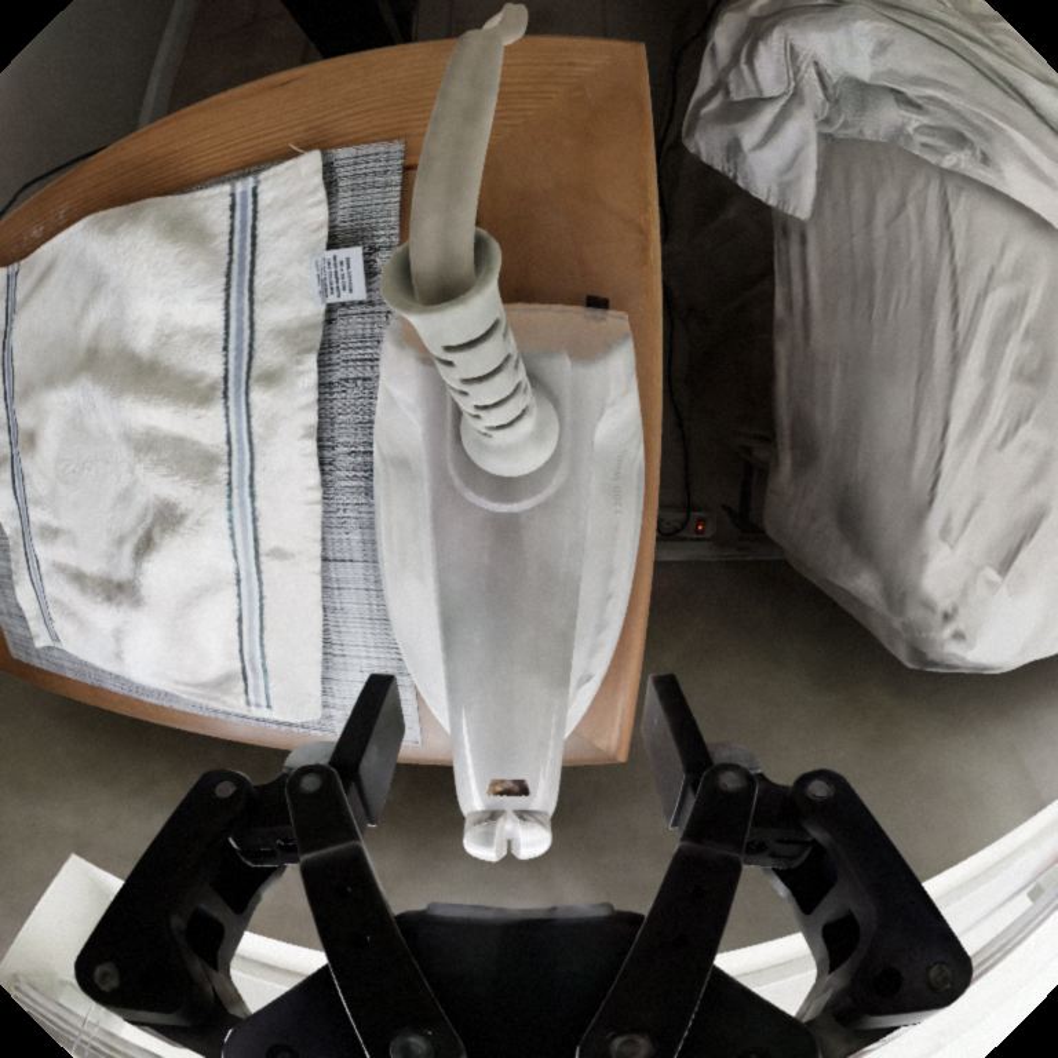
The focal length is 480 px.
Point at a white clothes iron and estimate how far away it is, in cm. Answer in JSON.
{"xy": [547, 409], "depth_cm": 8.5}
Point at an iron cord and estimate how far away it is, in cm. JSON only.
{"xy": [448, 186], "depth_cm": 4.1}
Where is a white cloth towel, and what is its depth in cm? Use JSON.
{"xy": [143, 575], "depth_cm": 21.6}
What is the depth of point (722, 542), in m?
0.89
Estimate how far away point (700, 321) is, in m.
0.72
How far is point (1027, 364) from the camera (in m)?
0.19
